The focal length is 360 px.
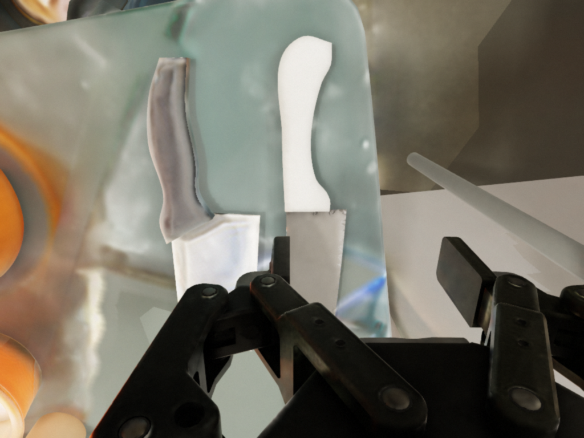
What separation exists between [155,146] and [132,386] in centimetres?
22.3

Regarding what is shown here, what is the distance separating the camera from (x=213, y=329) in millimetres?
110

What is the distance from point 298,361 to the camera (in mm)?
96

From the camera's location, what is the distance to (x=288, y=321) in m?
0.094

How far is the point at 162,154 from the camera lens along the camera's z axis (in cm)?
27.2

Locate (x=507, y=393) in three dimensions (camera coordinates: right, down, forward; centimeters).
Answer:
(4.2, 3.4, 7.1)

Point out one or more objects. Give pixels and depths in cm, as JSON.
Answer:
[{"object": "cleaver", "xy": [206, 232], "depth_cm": 30.9}, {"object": "long knife", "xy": [301, 184], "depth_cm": 28.6}]

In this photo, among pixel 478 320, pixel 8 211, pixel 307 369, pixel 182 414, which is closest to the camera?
pixel 182 414

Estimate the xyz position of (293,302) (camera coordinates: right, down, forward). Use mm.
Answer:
(1, 25, 106)

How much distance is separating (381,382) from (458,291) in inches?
3.40

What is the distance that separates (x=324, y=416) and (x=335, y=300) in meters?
0.267

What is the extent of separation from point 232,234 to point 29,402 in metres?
0.257

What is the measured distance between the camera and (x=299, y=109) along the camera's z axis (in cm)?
26.5

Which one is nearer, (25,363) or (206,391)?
(206,391)

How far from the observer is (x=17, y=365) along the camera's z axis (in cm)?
33.3

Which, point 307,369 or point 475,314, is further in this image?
point 475,314

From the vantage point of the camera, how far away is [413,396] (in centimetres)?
7.0

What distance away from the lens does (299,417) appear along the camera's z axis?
0.074m
